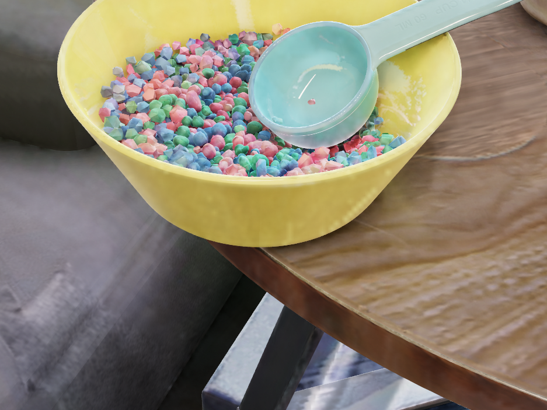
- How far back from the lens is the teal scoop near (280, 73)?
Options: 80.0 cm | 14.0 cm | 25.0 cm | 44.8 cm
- 44.8 cm
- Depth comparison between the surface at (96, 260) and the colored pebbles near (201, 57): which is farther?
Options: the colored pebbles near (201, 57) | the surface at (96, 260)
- the surface at (96, 260)
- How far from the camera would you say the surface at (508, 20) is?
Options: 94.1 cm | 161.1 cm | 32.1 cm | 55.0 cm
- 55.0 cm
